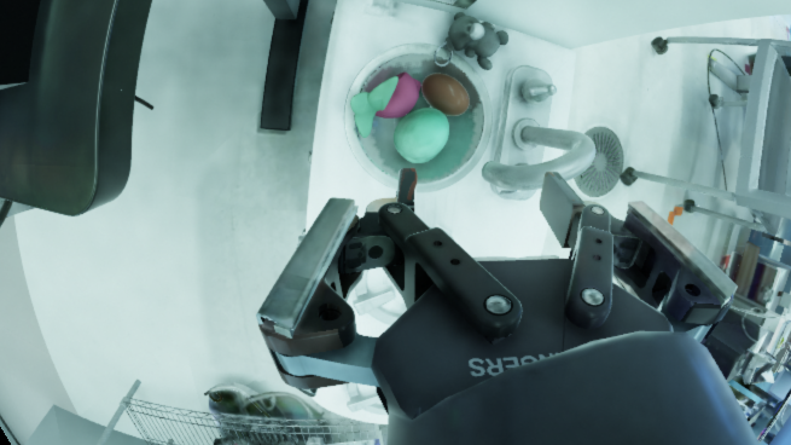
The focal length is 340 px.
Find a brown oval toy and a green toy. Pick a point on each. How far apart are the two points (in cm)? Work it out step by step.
Brown oval toy: pixel (446, 96), depth ≈ 35.9 cm
Green toy: pixel (419, 137), depth ≈ 35.1 cm
Gap in the image plane ≈ 5.5 cm
Depth gap = 35.9 − 35.1 = 0.8 cm
Straight-line distance = √(gap in the image plane² + depth gap²) = √(5.5² + 0.8²) = 5.6 cm
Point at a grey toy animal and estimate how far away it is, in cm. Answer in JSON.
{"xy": [488, 41], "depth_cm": 32.6}
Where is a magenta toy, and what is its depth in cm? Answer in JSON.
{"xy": [381, 100], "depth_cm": 33.6}
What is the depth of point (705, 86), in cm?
102.8
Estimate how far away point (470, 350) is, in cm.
6.8
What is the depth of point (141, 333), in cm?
72.3
